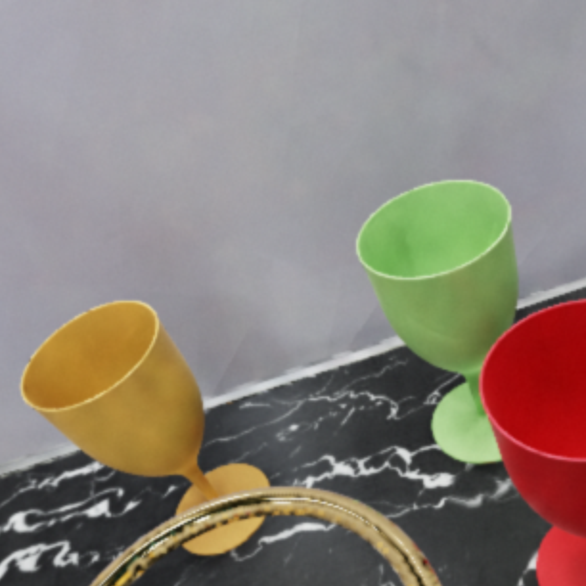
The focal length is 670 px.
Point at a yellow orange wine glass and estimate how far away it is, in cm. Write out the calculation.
Location: (69, 380)
Edge pixels: (90, 456), (197, 384)
Apparent size = √((197 - 90)² + (456 - 384)²) = 129 px
Physical size ≈ 7.2 cm
Depth = focal length × physical size / apparent size = 670 × 7.2 / 129 = 37.4 cm
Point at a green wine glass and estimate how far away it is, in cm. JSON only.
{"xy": [428, 292], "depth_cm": 33.5}
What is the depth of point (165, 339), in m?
0.374
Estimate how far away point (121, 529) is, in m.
0.505
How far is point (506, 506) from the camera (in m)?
0.422
